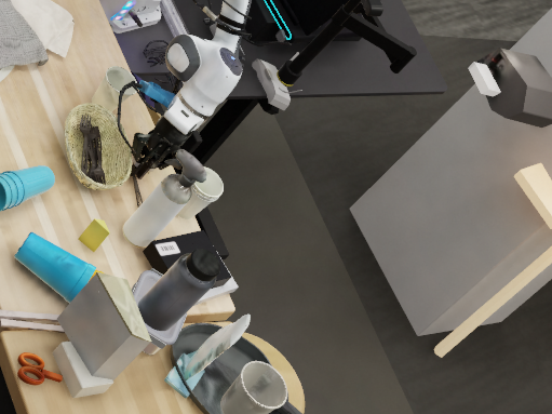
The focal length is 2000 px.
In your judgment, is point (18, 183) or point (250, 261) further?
point (250, 261)

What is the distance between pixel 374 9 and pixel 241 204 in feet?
5.496

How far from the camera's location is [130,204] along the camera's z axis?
437.2cm

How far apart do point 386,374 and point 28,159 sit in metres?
2.020

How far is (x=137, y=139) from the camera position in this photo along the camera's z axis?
14.237ft

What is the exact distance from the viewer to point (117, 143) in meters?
4.412

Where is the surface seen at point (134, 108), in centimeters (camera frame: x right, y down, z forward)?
(-32.2, -22.4, 456.1)

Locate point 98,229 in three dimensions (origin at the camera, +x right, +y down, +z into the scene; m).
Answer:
(-0.371, 0.047, 4.186)

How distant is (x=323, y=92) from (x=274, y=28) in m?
0.209

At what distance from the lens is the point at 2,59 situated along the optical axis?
4382mm

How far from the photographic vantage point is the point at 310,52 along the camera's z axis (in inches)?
195.87

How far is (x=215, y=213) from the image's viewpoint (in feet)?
19.708

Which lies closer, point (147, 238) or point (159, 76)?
point (147, 238)

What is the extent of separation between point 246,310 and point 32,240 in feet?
6.056

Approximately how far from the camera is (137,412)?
158.94 inches

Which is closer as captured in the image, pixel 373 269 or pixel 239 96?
pixel 239 96

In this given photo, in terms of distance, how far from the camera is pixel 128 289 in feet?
12.884
